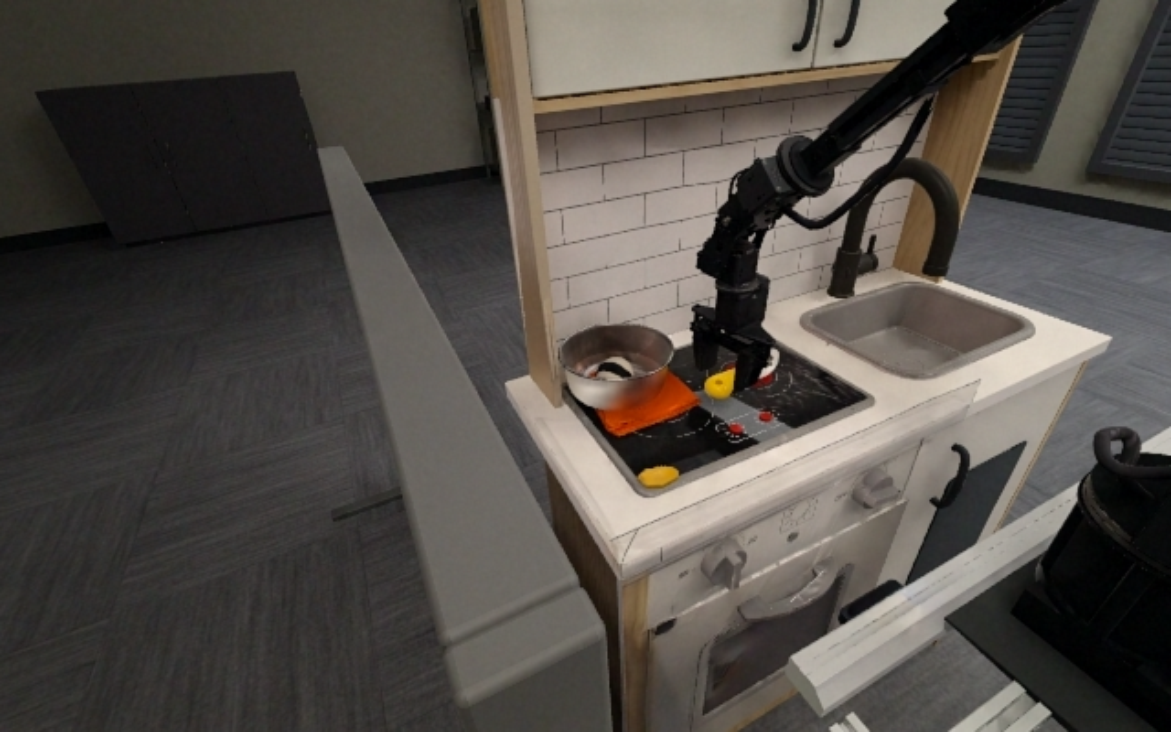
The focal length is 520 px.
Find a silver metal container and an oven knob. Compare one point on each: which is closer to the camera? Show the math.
Silver metal container: at (588, 344), depth ≈ 58.8 cm
Oven knob: at (880, 484), depth ≈ 50.3 cm
Depths: 50.3 < 58.8
Closer to the camera: oven knob
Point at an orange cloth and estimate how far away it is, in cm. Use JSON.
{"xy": [628, 421], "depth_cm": 51.1}
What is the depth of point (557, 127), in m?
0.495
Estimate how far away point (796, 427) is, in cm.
50.2
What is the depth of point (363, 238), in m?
0.464
